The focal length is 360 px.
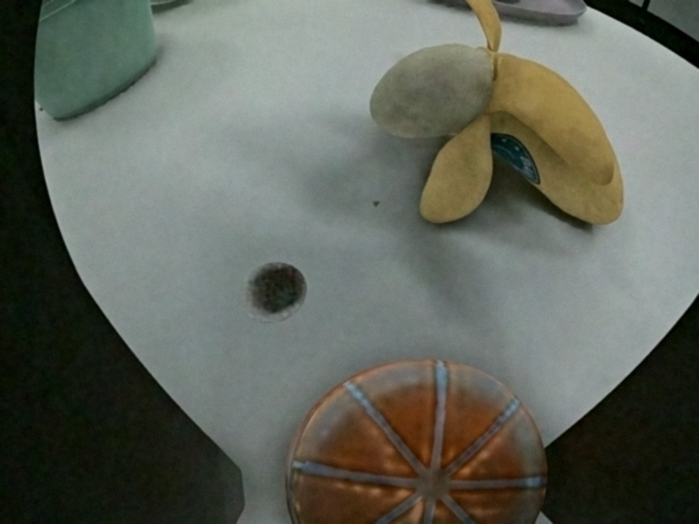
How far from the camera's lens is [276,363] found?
106 millimetres

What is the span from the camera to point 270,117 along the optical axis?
170mm

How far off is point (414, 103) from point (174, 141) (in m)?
0.13

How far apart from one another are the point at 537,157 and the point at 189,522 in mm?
143

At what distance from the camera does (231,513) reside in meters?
0.06

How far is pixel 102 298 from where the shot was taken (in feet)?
0.39

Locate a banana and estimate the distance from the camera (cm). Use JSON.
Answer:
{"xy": [563, 141], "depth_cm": 8.7}

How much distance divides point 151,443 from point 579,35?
41.8cm

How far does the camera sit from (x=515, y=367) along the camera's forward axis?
10.2cm

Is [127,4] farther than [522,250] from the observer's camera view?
Yes

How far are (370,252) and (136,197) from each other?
0.366ft

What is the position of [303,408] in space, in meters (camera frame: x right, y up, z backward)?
(-0.013, -0.043, -0.098)

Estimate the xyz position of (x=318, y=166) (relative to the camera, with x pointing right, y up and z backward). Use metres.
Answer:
(-0.013, 0.041, -0.149)

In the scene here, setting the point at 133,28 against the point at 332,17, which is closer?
the point at 133,28

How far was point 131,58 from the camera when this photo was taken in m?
0.19

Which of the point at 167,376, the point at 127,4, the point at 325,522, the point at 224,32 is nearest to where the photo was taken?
the point at 325,522

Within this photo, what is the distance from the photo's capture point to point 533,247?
0.412 feet

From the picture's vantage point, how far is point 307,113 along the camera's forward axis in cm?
17.1
